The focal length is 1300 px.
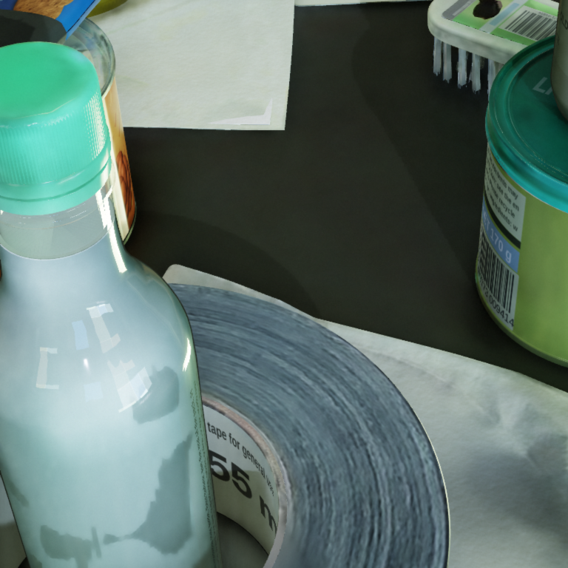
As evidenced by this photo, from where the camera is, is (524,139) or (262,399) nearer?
(262,399)

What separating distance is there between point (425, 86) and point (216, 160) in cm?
9.0

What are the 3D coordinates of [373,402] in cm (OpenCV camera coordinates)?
(2.2, 3.0, 32.4)

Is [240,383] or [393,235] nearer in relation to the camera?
[240,383]

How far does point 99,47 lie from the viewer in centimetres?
42.4

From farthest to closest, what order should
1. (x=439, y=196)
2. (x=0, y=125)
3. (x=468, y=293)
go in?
1. (x=439, y=196)
2. (x=468, y=293)
3. (x=0, y=125)

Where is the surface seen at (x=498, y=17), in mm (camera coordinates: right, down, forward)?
(79, -99, 482)

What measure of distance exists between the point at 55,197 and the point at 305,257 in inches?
8.24

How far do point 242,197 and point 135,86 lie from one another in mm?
76

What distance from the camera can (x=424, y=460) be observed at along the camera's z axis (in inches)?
12.22

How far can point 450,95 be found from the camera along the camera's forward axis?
1.627 ft

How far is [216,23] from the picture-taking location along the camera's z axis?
52.7 cm

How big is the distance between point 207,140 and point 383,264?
0.305 ft

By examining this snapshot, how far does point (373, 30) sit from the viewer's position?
530 millimetres

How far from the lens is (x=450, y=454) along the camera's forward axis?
37.0 centimetres

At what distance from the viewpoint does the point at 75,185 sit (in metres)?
0.23

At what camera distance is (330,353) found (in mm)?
337

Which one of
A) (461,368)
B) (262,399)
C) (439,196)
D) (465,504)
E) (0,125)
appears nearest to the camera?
(0,125)

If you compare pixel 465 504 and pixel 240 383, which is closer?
pixel 240 383

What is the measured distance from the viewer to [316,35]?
529 mm

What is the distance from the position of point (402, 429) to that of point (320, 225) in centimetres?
14.1

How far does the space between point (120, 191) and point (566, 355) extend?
0.15 meters

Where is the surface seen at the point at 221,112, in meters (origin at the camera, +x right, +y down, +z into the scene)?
(-0.024, -0.065, 0.490)
